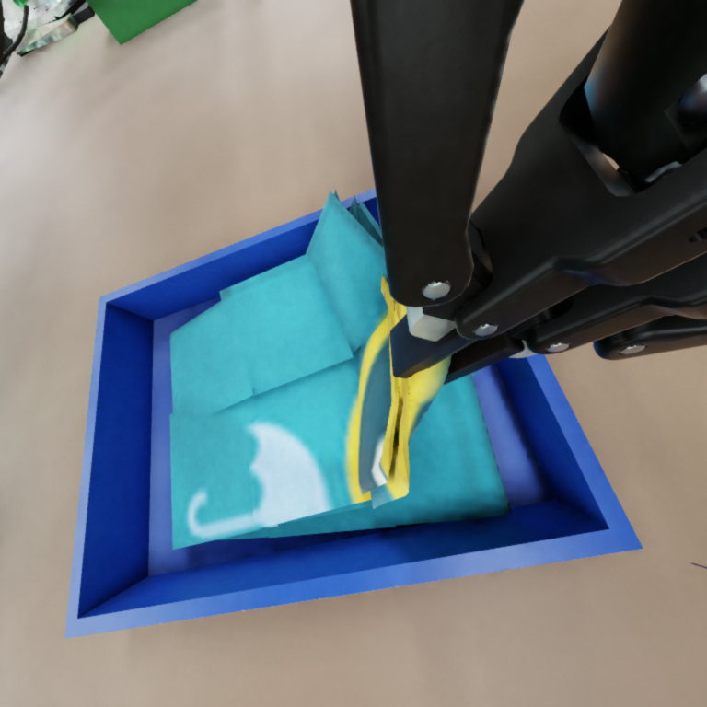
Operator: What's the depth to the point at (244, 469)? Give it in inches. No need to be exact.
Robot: 6 inches.
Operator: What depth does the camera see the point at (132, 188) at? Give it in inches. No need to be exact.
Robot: 12 inches.
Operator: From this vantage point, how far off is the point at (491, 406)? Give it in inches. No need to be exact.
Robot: 6 inches.
